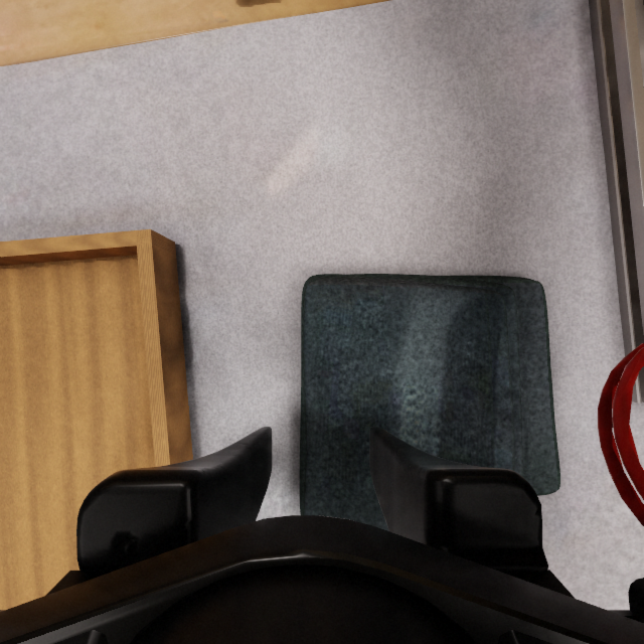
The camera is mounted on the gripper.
(1) i need the depth for the wooden tray wall near <162, 373>
Report lengths in cm. Spell it out.
Solution: fifteen centimetres
(2) Out of the point at <154, 21> and the point at <639, 642>, which is closer in?
Solution: the point at <639, 642>
(3) Need depth of the point at <589, 249> from the camera. Report lengths in cm. Spell it out.
Solution: eighteen centimetres
(4) Depth reading at the point at <597, 448>? Report lengths in cm. Spell it out.
Solution: eighteen centimetres
(5) How far apart are the point at <589, 249> and the wooden tray wall near <162, 373> in real space, point to point? Report lengths in cm. Spell it out.
Solution: twenty-six centimetres
(6) How far apart are the point at <501, 68> and the point at <642, 335> in real space, point to point? Report lengths in cm. Spell it out.
Solution: eighteen centimetres
